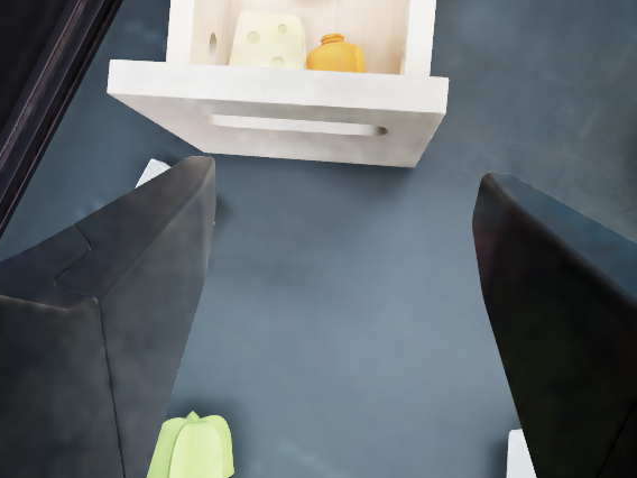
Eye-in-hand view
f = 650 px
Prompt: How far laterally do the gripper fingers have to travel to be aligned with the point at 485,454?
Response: right by 9.4 cm

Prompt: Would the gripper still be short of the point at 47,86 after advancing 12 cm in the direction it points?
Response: yes

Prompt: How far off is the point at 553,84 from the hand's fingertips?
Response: around 27.8 cm

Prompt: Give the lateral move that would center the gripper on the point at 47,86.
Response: left by 15.2 cm

